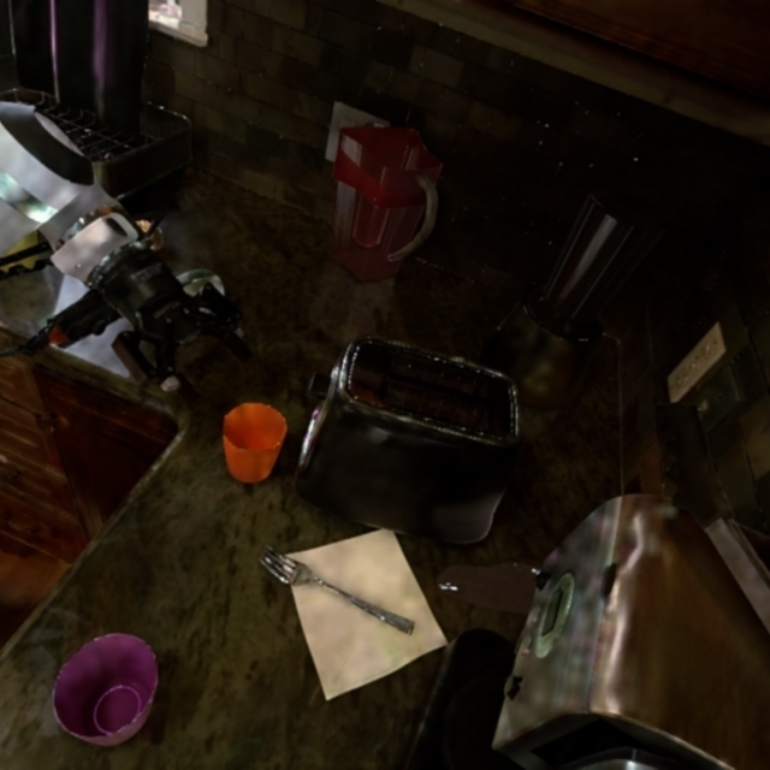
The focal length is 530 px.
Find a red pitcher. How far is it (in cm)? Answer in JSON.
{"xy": [374, 169], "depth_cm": 89.7}
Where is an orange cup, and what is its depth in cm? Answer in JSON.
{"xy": [246, 434], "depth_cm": 69.9}
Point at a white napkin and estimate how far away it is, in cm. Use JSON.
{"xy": [365, 655], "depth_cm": 57.0}
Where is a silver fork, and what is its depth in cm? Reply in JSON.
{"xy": [301, 579], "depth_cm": 60.6}
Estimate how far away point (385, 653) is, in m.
0.576
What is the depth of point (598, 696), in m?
0.266
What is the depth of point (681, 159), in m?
0.901
